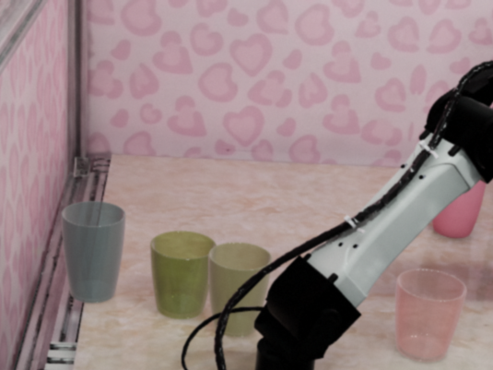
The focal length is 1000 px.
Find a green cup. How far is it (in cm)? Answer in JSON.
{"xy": [170, 291], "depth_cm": 123.6}
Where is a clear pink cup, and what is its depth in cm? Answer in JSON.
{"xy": [439, 315], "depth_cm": 117.1}
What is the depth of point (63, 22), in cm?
163.7
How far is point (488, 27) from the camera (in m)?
1.77
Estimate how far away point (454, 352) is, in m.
1.24
